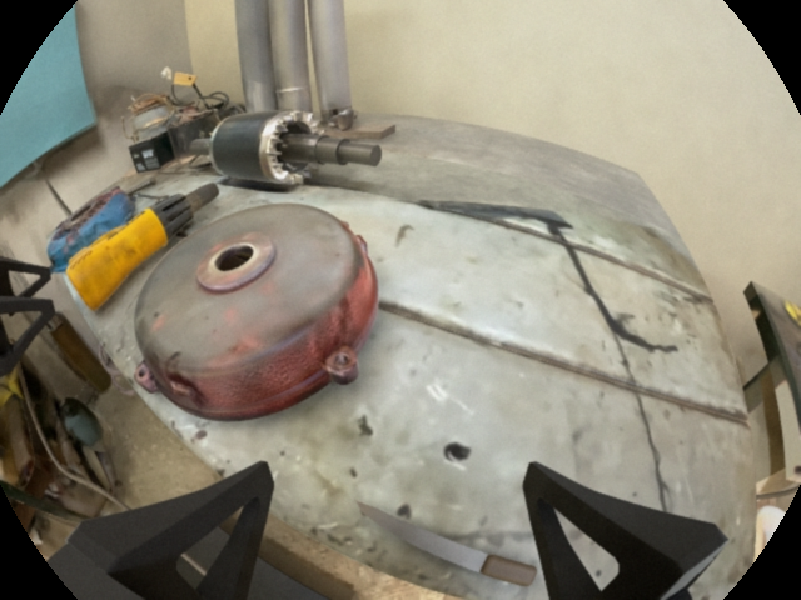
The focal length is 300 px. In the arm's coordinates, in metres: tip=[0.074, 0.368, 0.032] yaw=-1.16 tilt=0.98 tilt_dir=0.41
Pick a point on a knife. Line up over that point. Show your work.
Knife: at (449, 550)
Spot straight below the gripper: (397, 502)
Error right in the picture ≈ 0.029 m
Error up in the picture ≈ -0.032 m
Picture right, in the arm's axes = (cos(yaw), sin(yaw)) = (cos(-1.16), sin(-1.16)) = (0.399, -0.917)
Picture up, in the arm's axes = (-sin(yaw), cos(yaw)) = (0.917, 0.399)
Move = error right * picture right + error up * picture up = 0.029 * (0.399, -0.917) + (-0.032) * (0.917, 0.399) = (-0.018, -0.039) m
New position = tip + move = (0.074, 0.368) + (-0.018, -0.039) = (0.056, 0.329) m
Length of the move = sqrt((-0.018)^2 + (-0.039)^2) = 0.043 m
Lined up before the move (within 0.02 m)? 0.043 >= 0.02, so no
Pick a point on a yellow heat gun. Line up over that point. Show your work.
Yellow heat gun: at (122, 245)
Spot straight below the gripper: (397, 502)
Error right in the picture ≈ -0.344 m
Error up in the picture ≈ 0.208 m
Picture right, in the arm's axes = (cos(yaw), sin(yaw)) = (cos(-1.16), sin(-1.16)) = (0.399, -0.917)
Picture up, in the arm's axes = (-sin(yaw), cos(yaw)) = (0.917, 0.399)
Move = error right * picture right + error up * picture up = -0.344 * (0.399, -0.917) + 0.208 * (0.917, 0.399) = (0.053, 0.398) m
New position = tip + move = (0.074, 0.368) + (0.053, 0.398) = (0.127, 0.766) m
Length of the move = sqrt(0.053^2 + 0.398^2) = 0.402 m
Lined up before the move (within 0.02 m)? 0.402 >= 0.02, so no
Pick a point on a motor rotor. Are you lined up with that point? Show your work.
Motor rotor: at (262, 145)
Spot straight below the gripper: (397, 502)
Error right in the picture ≈ -0.195 m
Error up in the picture ≈ 0.386 m
Picture right, in the arm's axes = (cos(yaw), sin(yaw)) = (cos(-1.16), sin(-1.16)) = (0.399, -0.917)
Picture up, in the arm's axes = (-sin(yaw), cos(yaw)) = (0.917, 0.399)
Move = error right * picture right + error up * picture up = -0.195 * (0.399, -0.917) + 0.386 * (0.917, 0.399) = (0.276, 0.333) m
New position = tip + move = (0.074, 0.368) + (0.276, 0.333) = (0.350, 0.701) m
Length of the move = sqrt(0.276^2 + 0.333^2) = 0.433 m
Lined up (within 0.02 m)? 0.433 >= 0.02, so no
